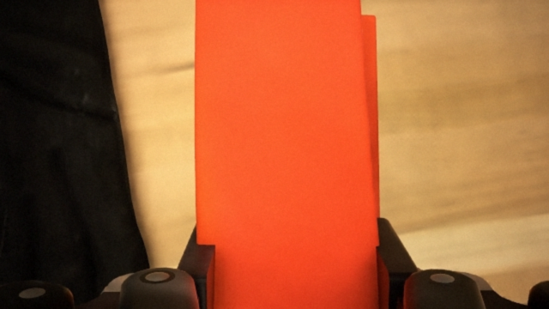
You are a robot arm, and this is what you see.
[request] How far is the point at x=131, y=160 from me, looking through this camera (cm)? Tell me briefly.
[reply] The point at x=131, y=160 is at a depth of 34.7 cm.
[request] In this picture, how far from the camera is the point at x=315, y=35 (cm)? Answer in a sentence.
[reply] From where the picture was taken, the point at x=315, y=35 is about 13.9 cm away.
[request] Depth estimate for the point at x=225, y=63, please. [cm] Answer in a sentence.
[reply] The distance between the lens and the point at x=225, y=63 is 13.8 cm.
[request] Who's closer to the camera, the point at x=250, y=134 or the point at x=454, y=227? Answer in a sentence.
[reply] Of the two, the point at x=250, y=134 and the point at x=454, y=227, the one nearest the camera is the point at x=250, y=134.
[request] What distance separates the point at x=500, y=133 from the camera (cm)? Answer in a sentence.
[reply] The picture puts the point at x=500, y=133 at a depth of 34.7 cm.
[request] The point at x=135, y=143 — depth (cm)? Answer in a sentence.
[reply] The point at x=135, y=143 appears at a camera distance of 35.0 cm.
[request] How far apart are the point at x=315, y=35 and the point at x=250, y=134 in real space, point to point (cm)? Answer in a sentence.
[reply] The vector from the point at x=315, y=35 to the point at x=250, y=134 has a length of 2.6 cm.
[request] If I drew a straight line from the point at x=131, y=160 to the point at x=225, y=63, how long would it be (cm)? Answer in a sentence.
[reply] The 3D distance between the point at x=131, y=160 and the point at x=225, y=63 comes to 22.1 cm.
